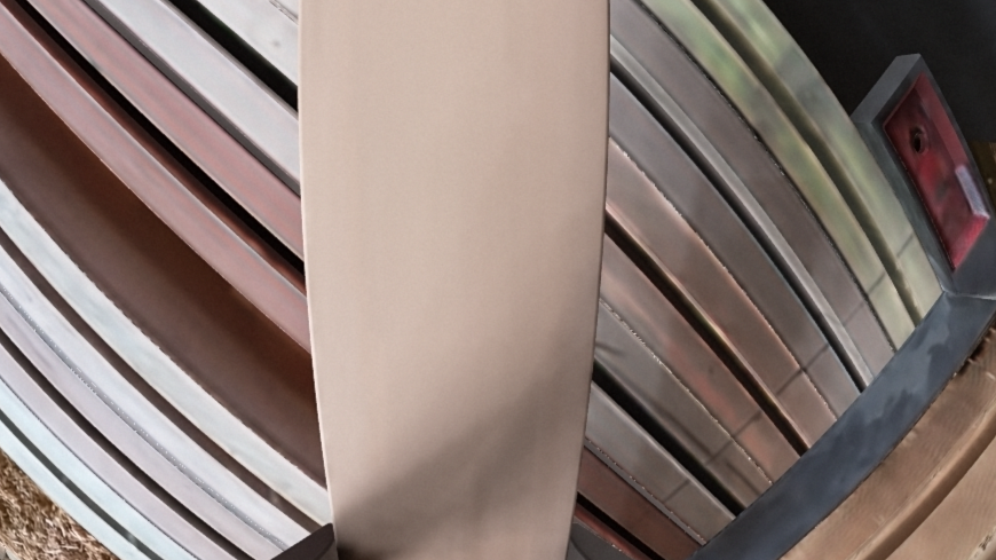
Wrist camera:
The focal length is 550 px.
Q1. What's the range from the camera to the try square at [904, 107]?
1. 0.14 m 2. 0.08 m
A1. 1

Q2. In the wrist cam view, is the try square at [904, 107] up or down from where the gripper points, and by how much?
1. up by 0.12 m 2. down by 0.12 m
A2. 1

Q3. The try square at [904, 107] — left of the gripper or not?
1. Yes 2. No
A3. 2

